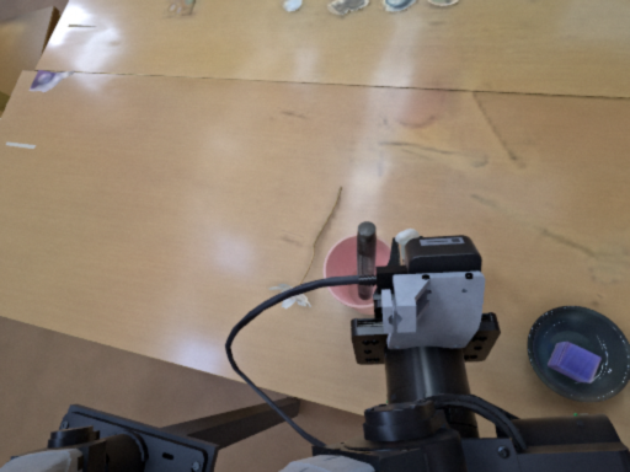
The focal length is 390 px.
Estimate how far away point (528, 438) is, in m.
0.21
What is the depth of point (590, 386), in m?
0.38
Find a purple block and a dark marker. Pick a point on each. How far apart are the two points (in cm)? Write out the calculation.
Purple block: pixel (561, 357), depth ≈ 37.4 cm
Dark marker: pixel (367, 266), depth ≈ 40.3 cm
Offset across the image ≈ 20.3 cm
Depth offset = 40.3 - 37.4 = 2.9 cm
Straight-line distance = sqrt(offset across the image^2 + depth offset^2) = sqrt(20.3^2 + 2.9^2) = 20.5 cm
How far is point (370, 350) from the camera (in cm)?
29.7
